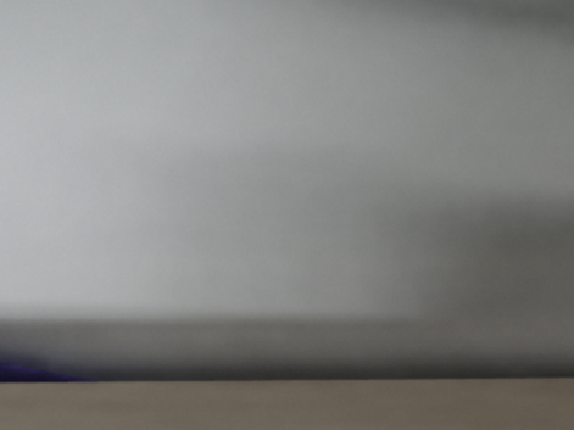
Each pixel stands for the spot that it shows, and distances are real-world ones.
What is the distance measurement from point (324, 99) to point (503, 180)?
0.023m

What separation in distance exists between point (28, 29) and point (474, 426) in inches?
2.60

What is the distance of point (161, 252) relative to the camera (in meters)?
0.172

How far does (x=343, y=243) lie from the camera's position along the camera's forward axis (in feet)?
0.565

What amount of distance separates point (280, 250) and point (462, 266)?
0.022 m

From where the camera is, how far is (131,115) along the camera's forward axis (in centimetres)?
16.7

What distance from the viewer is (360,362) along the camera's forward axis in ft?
0.579

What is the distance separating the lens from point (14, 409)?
0.529 feet

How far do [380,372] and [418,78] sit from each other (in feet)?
0.118

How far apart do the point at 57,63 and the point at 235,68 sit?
20mm

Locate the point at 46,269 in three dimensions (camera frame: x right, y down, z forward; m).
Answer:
(-0.028, 0.006, 0.172)

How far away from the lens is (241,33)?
0.165m

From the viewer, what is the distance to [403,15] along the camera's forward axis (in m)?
0.165

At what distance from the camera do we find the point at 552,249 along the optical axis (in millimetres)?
173

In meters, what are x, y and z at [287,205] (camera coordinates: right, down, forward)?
(0.000, -0.001, 0.171)

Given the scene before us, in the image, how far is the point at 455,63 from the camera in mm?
167

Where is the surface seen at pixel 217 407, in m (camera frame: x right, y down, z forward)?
(-0.008, 0.021, 0.162)
